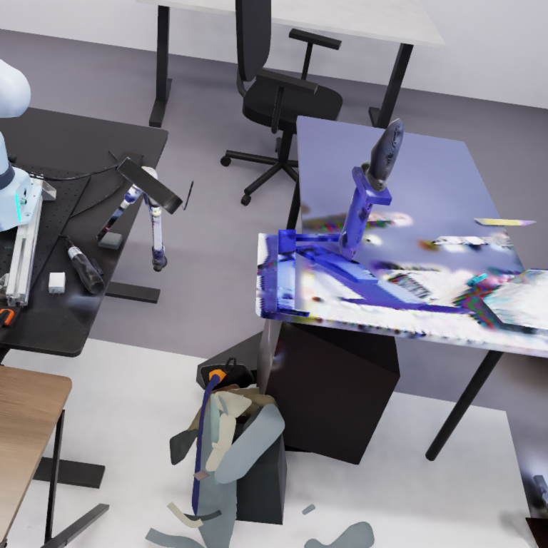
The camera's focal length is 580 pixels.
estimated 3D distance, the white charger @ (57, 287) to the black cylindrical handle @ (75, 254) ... 0.4 ft
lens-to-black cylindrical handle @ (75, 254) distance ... 4.7 ft
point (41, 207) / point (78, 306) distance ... 1.2 ft
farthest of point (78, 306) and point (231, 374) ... Point (231, 374)
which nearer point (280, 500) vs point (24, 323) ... Point (24, 323)
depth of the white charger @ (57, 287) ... 4.4 ft
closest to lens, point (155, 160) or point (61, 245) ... Point (61, 245)
